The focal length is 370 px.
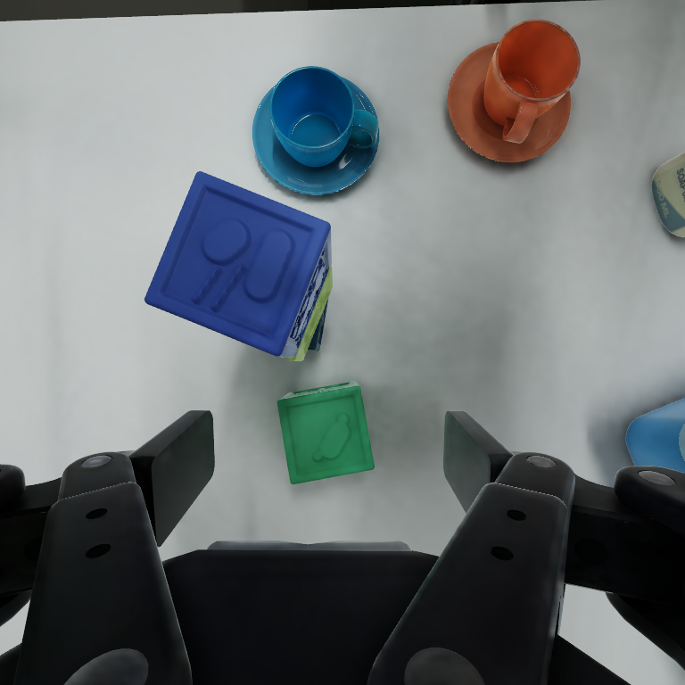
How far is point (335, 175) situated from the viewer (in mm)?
294

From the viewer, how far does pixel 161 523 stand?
8.7 cm

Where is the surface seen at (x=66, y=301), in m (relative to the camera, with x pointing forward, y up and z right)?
(0.289, 0.031, -0.214)

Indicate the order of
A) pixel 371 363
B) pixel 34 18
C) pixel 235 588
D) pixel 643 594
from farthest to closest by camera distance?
1. pixel 34 18
2. pixel 371 363
3. pixel 643 594
4. pixel 235 588

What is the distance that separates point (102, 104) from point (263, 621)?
15.10 inches

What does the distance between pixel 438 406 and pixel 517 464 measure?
8.75 inches

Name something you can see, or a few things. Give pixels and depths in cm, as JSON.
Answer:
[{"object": "green block", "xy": [317, 426], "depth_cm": 23.7}, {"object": "orange cup", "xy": [529, 91], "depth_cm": 29.7}, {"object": "blue block", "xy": [240, 249], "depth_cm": 13.7}, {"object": "blue cup", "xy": [313, 109], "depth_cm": 29.0}]

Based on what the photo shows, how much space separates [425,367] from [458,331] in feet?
0.124

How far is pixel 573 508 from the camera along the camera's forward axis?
6.9 centimetres

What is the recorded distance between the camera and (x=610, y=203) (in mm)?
301

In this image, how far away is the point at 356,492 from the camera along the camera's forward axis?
28.7 cm

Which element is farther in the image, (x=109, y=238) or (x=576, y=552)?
(x=109, y=238)

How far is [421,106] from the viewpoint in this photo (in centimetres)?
30.2

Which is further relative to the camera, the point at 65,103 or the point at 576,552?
the point at 65,103

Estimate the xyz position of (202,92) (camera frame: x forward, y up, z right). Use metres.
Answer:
(0.299, 0.200, -0.112)

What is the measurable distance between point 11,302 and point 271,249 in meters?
0.275

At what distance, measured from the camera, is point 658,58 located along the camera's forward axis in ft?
1.009

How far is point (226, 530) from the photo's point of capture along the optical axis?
0.283m
